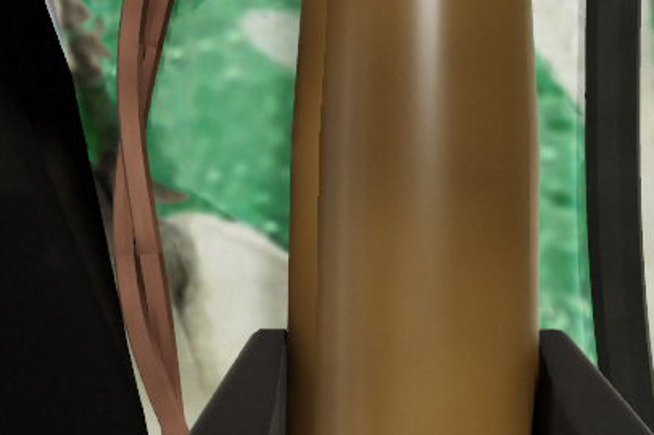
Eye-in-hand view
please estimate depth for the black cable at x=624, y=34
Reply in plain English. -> The z-distance from the camera to the black cable at x=624, y=34 is 0.209 m.
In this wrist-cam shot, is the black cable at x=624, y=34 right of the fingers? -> Yes.
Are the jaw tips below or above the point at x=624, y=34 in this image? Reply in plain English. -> The jaw tips appear below the point at x=624, y=34 in the image.
